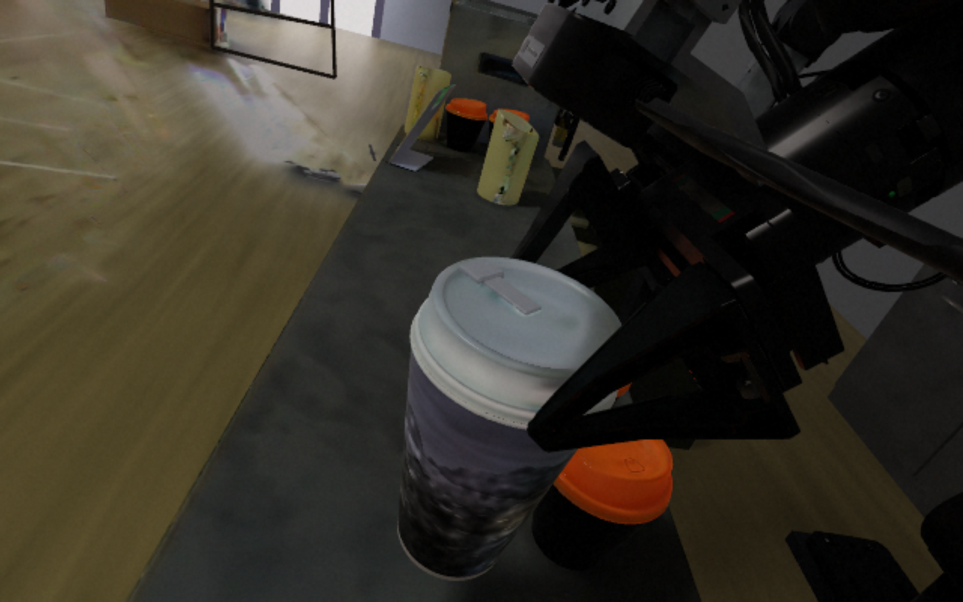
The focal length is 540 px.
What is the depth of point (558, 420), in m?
0.187
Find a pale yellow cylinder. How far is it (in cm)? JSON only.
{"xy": [503, 178], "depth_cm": 91.5}
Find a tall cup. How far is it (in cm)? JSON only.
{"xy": [441, 503], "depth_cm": 22.9}
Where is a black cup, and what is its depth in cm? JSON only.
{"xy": [563, 542], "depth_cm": 35.4}
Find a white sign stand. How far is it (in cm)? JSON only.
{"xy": [407, 158], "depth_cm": 102.2}
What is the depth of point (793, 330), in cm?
16.9
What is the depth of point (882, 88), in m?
0.170
